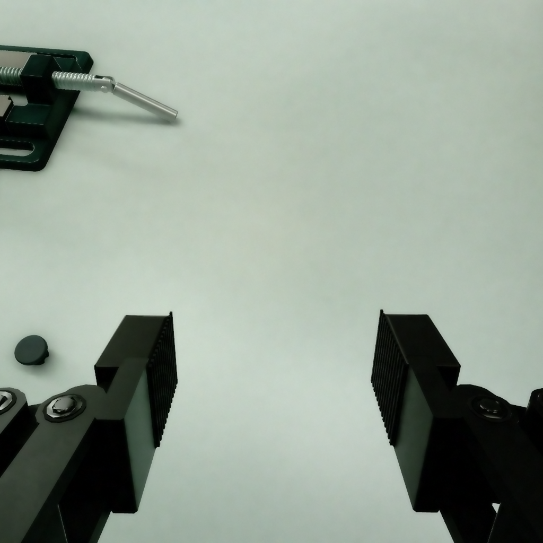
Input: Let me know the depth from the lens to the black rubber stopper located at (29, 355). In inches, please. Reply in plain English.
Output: The camera is separated from the black rubber stopper located at (29, 355) by 11.3 in.
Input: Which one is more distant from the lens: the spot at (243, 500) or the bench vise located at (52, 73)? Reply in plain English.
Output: For the spot at (243, 500) versus the bench vise located at (52, 73), the deeper object is the bench vise located at (52, 73).
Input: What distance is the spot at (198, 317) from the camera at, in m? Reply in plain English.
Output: Seen from the camera, the spot at (198, 317) lies at a depth of 0.314 m.
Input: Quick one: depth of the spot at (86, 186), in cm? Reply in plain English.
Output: The spot at (86, 186) has a depth from the camera of 36.8 cm.
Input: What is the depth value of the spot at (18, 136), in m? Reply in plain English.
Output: The distance from the camera to the spot at (18, 136) is 0.381 m.
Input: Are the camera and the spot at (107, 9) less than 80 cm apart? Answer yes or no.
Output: Yes.
